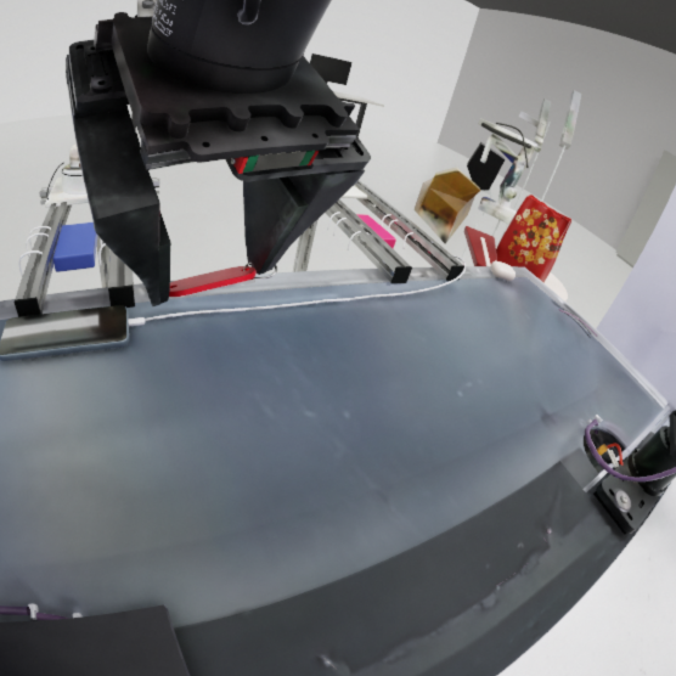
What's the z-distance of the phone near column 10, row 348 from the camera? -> Roughly 314mm.
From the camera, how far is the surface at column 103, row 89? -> Roughly 107mm from the viewpoint.
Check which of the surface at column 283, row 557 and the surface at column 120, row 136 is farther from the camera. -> the surface at column 283, row 557
